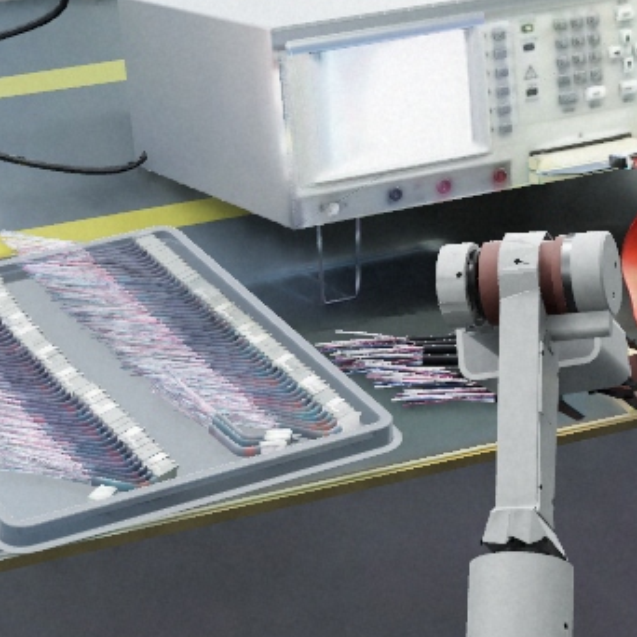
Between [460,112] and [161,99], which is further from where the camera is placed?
[161,99]

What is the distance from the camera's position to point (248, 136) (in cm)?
179.9

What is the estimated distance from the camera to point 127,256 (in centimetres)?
189.0

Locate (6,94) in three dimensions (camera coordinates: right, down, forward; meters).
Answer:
(-0.295, -0.212, 2.198)

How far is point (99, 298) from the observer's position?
1.820 m

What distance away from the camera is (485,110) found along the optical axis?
1.797 metres

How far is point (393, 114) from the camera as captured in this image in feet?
5.798

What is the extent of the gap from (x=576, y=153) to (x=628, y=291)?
0.117m

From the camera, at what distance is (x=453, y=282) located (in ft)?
4.090

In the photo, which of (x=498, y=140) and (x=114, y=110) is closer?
(x=498, y=140)

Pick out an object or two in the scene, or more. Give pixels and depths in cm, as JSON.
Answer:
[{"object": "wire harnesses", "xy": [185, 336], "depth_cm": 177.2}]

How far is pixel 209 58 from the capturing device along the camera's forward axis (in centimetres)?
184.5

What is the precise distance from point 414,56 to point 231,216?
0.283 meters

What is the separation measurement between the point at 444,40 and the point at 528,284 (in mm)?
576

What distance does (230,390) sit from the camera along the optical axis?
171.3 centimetres

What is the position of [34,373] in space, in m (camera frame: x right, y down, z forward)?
(-0.209, 0.040, 1.716)

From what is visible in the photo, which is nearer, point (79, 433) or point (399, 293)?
point (79, 433)

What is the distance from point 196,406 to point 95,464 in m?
0.108
